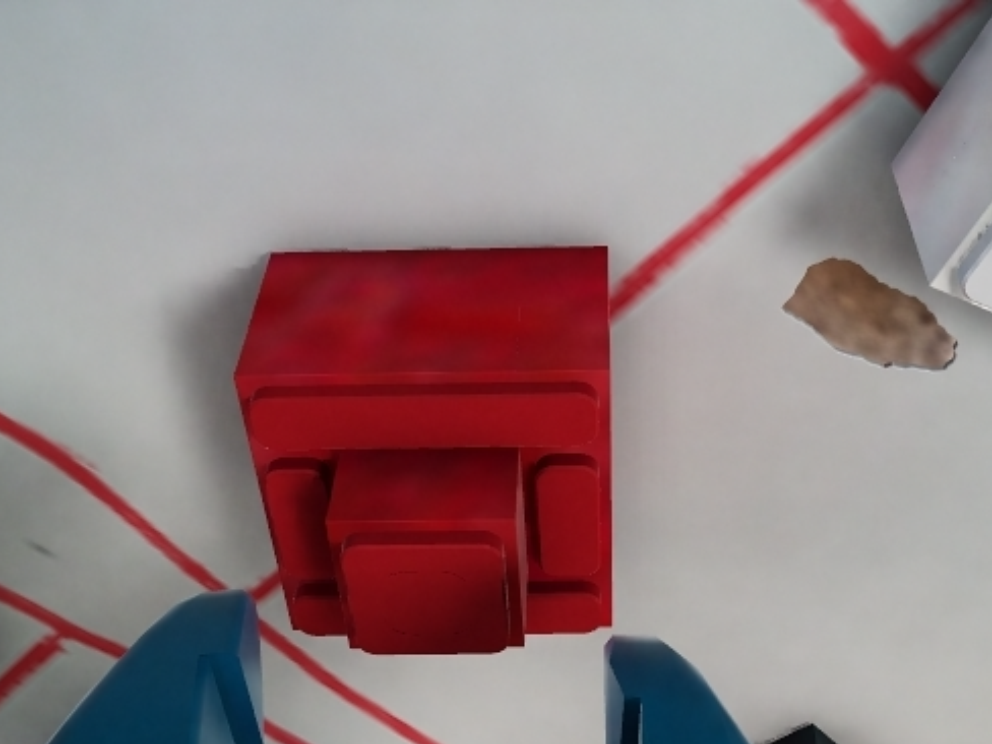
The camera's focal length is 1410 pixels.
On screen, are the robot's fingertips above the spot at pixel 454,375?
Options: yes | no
no
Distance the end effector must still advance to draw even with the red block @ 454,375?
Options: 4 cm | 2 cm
2 cm
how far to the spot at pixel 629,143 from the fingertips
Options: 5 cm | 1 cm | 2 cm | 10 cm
5 cm
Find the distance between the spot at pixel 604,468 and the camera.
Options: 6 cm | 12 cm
12 cm
